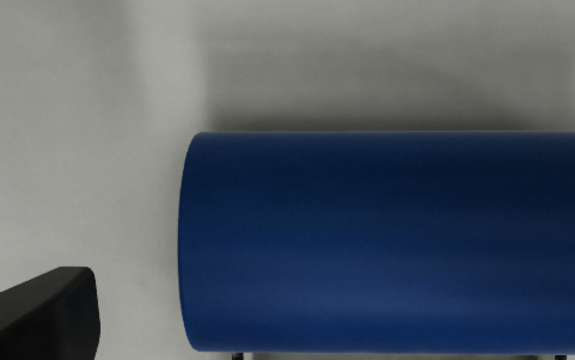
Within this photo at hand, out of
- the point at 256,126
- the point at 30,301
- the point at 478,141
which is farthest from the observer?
the point at 256,126

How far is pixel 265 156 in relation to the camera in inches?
4.76

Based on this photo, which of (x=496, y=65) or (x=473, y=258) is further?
(x=496, y=65)

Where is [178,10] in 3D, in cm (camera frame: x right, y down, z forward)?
(-1.7, -2.6, 13.7)

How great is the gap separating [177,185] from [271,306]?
0.038 metres

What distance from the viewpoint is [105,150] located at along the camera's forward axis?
146 mm

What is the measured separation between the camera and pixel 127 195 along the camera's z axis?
149mm

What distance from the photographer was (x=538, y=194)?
0.114 metres

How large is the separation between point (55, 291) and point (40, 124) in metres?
0.053

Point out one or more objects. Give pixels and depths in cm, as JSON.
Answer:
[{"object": "large blue cylinder", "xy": [350, 267], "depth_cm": 11.4}]

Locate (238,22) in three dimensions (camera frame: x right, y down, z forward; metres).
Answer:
(-0.008, -0.025, 0.137)

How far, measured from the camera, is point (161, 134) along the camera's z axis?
0.145m

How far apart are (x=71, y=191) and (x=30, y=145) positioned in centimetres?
1.0

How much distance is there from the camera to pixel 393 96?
14.0cm

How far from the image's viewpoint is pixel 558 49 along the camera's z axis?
5.33 inches

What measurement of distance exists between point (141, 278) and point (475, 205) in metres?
0.066

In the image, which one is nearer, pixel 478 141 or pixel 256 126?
pixel 478 141

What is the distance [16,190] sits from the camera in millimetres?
150
